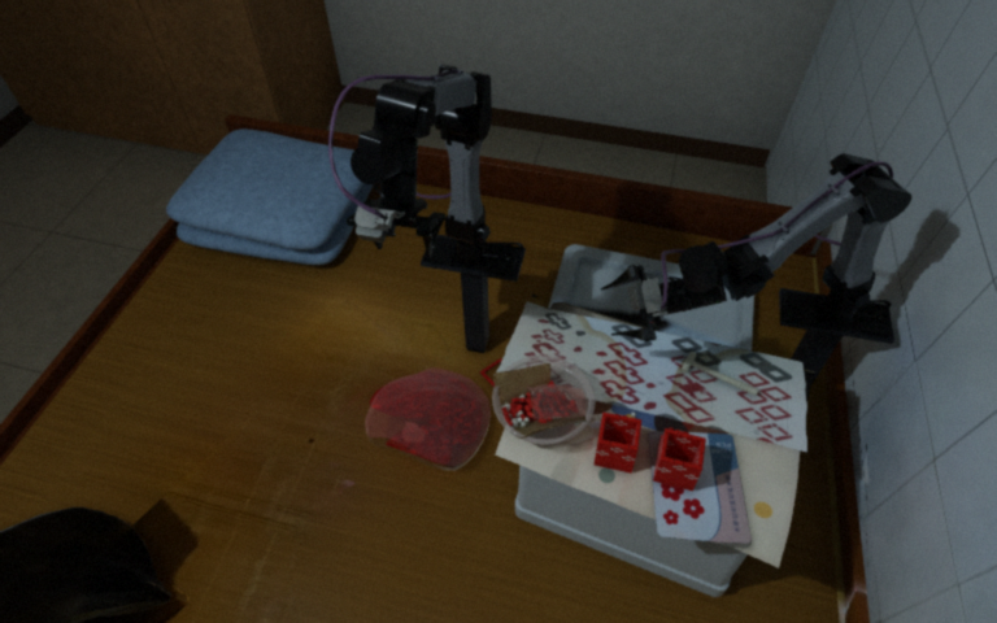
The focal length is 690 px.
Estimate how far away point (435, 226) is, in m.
1.157
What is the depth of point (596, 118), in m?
3.067
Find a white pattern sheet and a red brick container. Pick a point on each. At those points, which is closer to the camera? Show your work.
White pattern sheet: at (622, 384), depth ~ 137.8 cm
Red brick container: at (609, 451), depth ~ 121.4 cm
Comparison: 121.4 < 137.8
Answer: red brick container
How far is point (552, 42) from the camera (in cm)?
284.5
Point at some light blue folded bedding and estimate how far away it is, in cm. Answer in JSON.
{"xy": [288, 195], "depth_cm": 199.5}
